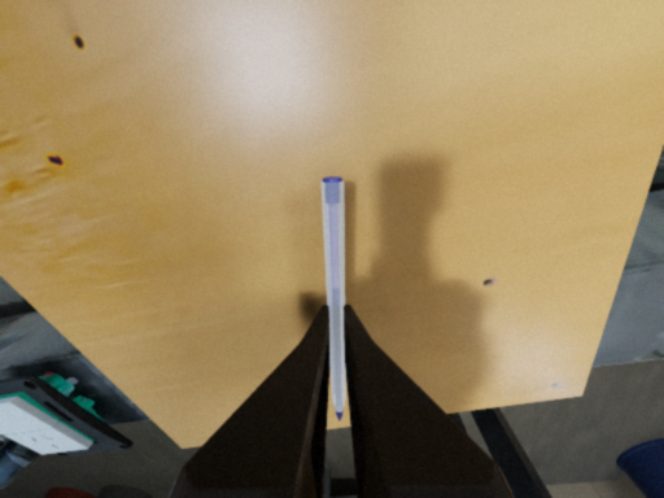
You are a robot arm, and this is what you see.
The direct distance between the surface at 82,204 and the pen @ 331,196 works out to 12.7cm.
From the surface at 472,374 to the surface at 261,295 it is 15.4cm.
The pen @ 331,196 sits 8.1cm from the camera.
